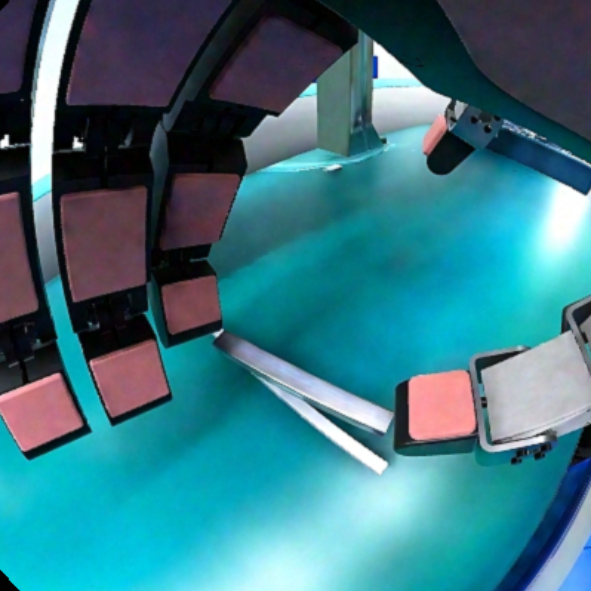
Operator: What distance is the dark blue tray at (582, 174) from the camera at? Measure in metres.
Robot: Roughly 0.235 m from the viewpoint.
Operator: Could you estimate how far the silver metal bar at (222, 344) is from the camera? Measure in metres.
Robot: Maybe 0.122 m.
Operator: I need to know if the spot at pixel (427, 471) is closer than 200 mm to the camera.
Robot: yes
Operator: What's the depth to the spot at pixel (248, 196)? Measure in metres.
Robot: I'd estimate 0.281 m.
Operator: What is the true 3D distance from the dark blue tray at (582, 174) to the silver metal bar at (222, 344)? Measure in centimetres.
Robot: Around 46.0 cm.
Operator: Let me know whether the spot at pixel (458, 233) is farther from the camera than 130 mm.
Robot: yes
